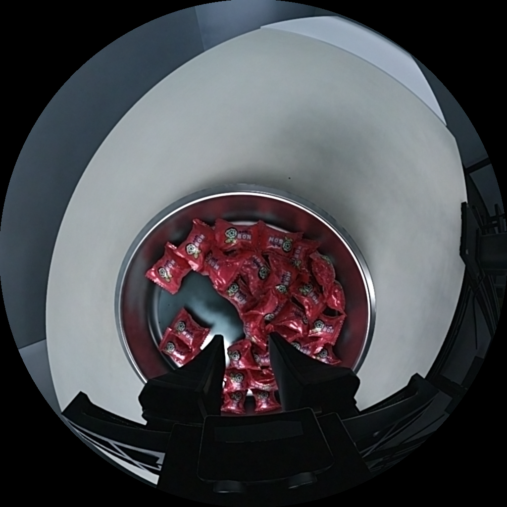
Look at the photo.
- Please give the three-axis offset from the jaws to pixel (x=93, y=200).
- 21.0 cm left, 13.2 cm up and 7.8 cm forward
- How would the gripper need to translate, in its own coordinates, for its tips to touch pixel (x=277, y=200)?
- 2.4 cm right, 10.2 cm up and 2.1 cm forward
- Advance the TCP 5 cm along its approach direction: would it remain short of the red candy at (x=251, y=331)? True or false?
- false
- Which horizontal and vertical shift centers the end effector on pixel (x=258, y=235)?
- 1.2 cm right and 7.5 cm up
- Along the tool's pointing axis, how far past the tip is pixel (x=258, y=235)?
- 4.1 cm
- Is the red candy at (x=251, y=331) left or right of the gripper, and by how much?
- 0.5 cm right
